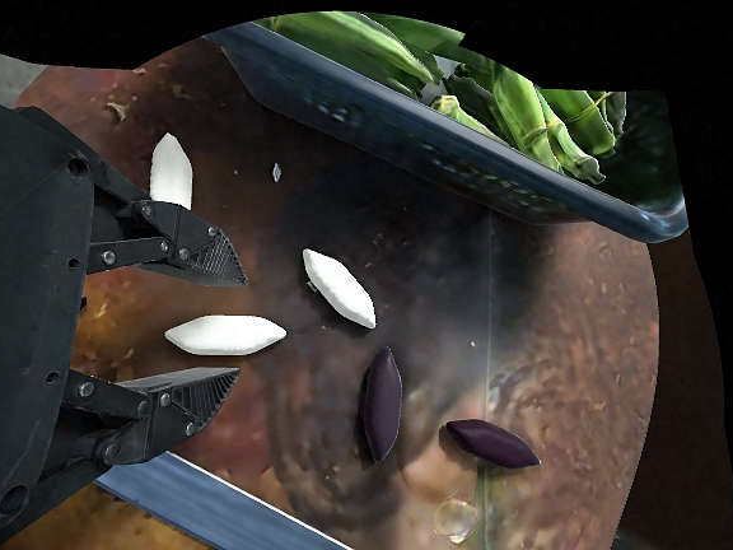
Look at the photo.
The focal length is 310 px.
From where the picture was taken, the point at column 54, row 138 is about 6 cm away.
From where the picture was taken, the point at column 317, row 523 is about 20 cm away.
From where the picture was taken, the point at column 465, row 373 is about 24 cm away.
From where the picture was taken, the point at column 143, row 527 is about 18 cm away.
